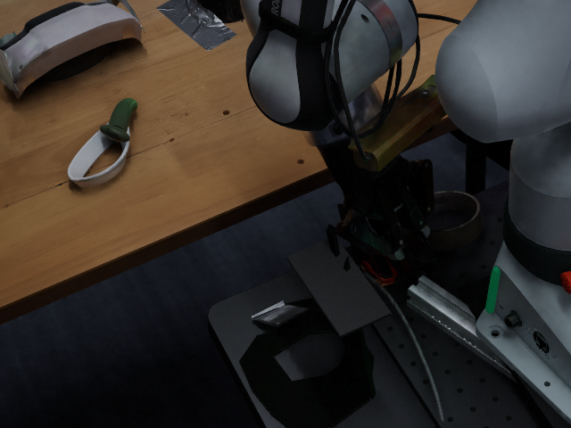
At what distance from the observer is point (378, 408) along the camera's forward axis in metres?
1.273

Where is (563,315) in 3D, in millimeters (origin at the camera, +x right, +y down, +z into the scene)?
(257, 94, 1173)

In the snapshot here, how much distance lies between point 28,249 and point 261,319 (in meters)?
0.293

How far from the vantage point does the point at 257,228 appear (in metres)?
2.602

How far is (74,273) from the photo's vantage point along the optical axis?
141.4 centimetres

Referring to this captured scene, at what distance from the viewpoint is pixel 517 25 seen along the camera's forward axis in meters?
0.972

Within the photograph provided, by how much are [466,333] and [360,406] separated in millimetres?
130

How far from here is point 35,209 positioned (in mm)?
1487

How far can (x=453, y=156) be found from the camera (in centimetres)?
269.1

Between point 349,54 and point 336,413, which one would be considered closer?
point 349,54

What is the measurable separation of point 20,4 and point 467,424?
0.903m

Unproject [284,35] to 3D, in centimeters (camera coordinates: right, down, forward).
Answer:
(-0.1, -15.3, 108.9)

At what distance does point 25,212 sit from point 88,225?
0.082 m

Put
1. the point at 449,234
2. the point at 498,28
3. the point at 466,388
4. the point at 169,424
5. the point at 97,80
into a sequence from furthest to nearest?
the point at 169,424
the point at 97,80
the point at 449,234
the point at 466,388
the point at 498,28

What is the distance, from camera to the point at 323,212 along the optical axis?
8.581 ft

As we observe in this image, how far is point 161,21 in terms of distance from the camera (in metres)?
1.705

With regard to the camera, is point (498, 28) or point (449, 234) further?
point (449, 234)
